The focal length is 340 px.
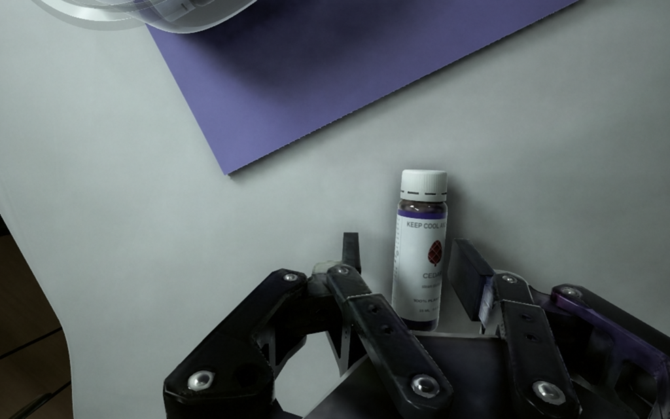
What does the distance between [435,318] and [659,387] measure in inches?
3.40

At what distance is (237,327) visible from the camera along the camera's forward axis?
0.305 feet

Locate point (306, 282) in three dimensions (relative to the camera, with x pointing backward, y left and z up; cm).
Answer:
(-11.7, 1.0, -2.5)

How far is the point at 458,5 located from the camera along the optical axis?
16.1 centimetres

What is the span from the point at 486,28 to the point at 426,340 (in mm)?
147

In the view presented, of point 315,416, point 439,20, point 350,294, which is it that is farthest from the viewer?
point 439,20

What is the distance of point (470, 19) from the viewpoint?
0.162 m

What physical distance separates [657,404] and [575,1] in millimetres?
167

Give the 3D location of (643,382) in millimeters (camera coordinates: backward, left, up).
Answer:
(-99, -90, -50)

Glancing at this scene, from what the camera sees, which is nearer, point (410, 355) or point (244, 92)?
point (410, 355)

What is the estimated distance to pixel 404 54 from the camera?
0.541 feet

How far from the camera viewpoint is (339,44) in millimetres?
165

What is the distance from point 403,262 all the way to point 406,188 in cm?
3.5

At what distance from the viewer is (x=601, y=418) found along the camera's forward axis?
73mm

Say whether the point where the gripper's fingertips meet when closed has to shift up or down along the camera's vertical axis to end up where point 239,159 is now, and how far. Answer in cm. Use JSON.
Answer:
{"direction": "up", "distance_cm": 4.7}

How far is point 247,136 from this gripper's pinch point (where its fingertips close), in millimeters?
97

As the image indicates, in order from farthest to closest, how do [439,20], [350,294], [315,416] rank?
[439,20]
[350,294]
[315,416]

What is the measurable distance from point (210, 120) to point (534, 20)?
0.164 m

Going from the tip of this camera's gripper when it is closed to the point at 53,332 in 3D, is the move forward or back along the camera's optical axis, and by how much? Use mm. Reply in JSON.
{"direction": "forward", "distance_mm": 495}

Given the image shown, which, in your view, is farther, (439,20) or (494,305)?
(439,20)

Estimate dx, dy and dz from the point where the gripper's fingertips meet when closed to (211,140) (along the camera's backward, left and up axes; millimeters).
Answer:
(-1, 97, 57)

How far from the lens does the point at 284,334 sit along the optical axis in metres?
0.119

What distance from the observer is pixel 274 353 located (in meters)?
0.105

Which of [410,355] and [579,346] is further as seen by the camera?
[579,346]

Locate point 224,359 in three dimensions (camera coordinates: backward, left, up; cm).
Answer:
(-8.2, 2.6, -3.6)

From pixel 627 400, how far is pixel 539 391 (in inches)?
2.12

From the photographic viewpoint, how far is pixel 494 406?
0.244ft
